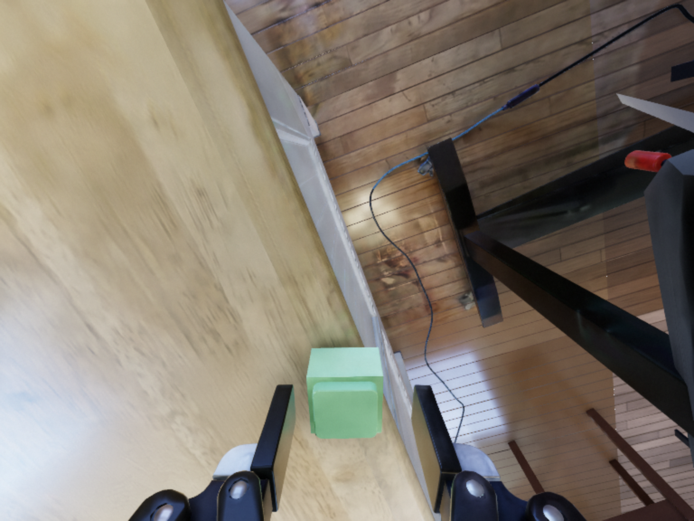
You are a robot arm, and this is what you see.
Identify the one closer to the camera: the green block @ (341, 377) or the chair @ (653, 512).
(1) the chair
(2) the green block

2

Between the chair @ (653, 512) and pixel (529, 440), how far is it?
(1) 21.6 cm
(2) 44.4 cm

2

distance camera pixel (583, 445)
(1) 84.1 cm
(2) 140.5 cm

2

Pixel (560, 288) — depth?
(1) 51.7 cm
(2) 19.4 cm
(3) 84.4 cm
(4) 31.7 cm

1

